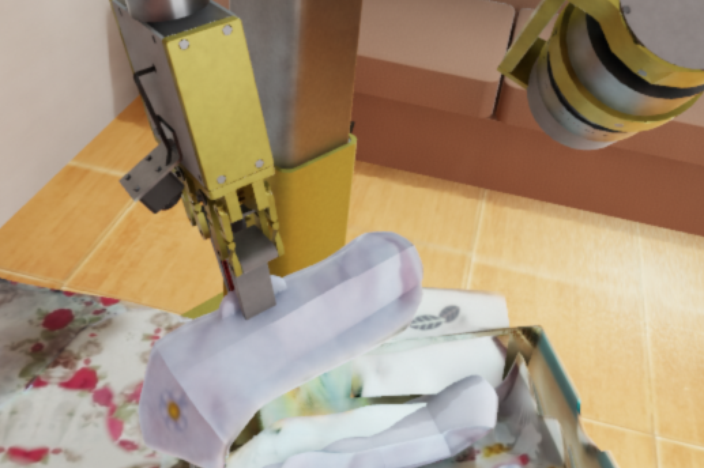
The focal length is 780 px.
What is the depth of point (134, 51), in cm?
43.4
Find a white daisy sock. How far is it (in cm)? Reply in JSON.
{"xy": [252, 369], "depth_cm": 50.3}
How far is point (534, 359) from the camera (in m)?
0.786
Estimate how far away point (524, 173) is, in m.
2.335
